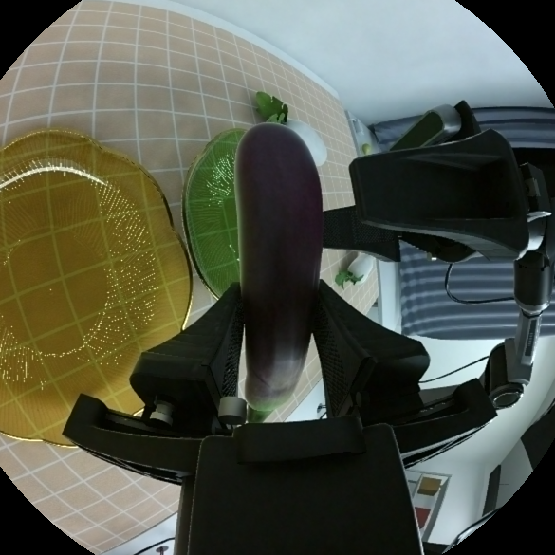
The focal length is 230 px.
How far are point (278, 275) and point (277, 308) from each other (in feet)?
0.045

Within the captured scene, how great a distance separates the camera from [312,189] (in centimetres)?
9.2

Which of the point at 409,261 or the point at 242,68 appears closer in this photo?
the point at 242,68

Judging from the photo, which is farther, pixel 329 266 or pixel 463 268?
pixel 463 268

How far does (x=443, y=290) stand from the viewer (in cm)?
102.6

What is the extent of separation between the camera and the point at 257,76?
30.5 centimetres

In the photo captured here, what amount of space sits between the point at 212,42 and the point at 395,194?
42.0cm

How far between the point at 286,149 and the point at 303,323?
0.251 feet

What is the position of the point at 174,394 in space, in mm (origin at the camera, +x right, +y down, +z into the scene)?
(-27, 31, 50)

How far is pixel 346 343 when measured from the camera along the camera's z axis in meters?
0.065

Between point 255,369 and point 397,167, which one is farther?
point 255,369

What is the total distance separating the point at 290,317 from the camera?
94 mm

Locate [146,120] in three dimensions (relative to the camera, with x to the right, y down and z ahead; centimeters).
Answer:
(-14.0, -16.9, 17.6)

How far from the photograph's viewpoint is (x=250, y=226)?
8.9 cm

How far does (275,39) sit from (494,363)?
779 mm

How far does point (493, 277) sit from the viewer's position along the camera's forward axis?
2.734ft

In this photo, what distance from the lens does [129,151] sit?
6.62 inches
